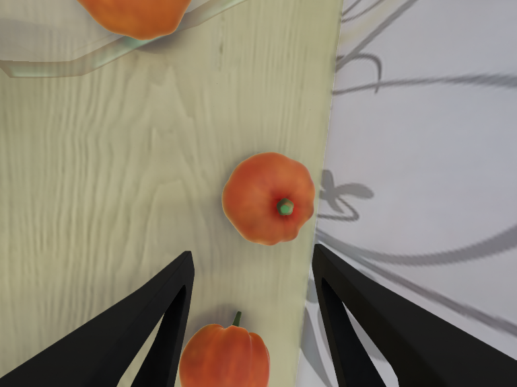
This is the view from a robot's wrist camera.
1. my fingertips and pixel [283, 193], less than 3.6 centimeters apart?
no
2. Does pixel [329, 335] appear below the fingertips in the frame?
yes
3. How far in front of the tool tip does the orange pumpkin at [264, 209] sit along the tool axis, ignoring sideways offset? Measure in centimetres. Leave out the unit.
6.9
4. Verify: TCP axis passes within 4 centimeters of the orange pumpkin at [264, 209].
yes
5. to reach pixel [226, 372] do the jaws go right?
no
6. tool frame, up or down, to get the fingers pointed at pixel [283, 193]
down
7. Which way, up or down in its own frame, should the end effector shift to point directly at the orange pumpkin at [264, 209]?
down
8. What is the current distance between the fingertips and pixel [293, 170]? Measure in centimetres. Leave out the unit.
9.6
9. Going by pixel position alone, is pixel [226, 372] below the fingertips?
yes
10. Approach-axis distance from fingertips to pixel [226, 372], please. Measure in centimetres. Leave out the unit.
1.0
